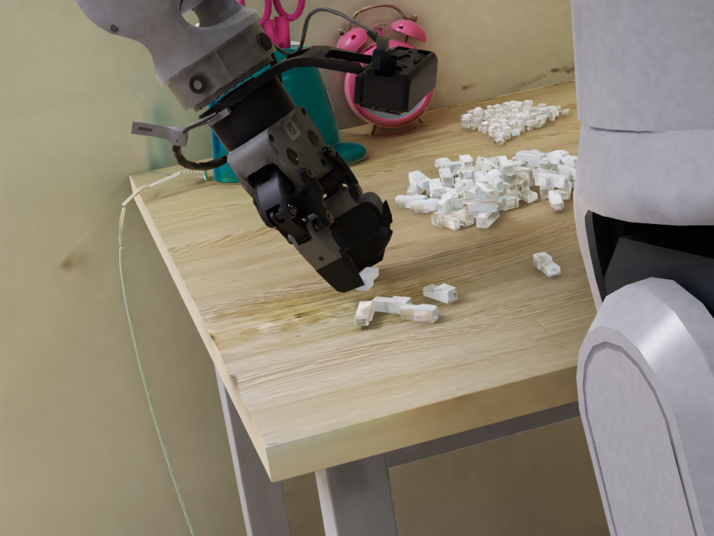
[INFO] depth reading for the connector housing at x=478, y=204 (m): 1.13
[INFO] depth reading for the white plastic connector at x=443, y=292 (m): 1.00
[INFO] depth reading for the surface at x=354, y=276 (m): 1.01
[INFO] depth reading for the surface at x=572, y=477 (m): 1.64
[INFO] depth reading for the surface at x=442, y=58 (m): 1.44
[INFO] depth reading for the white power cord at x=120, y=224 (m): 1.32
[INFO] the surface at x=568, y=467 distance from viewpoint (m): 1.64
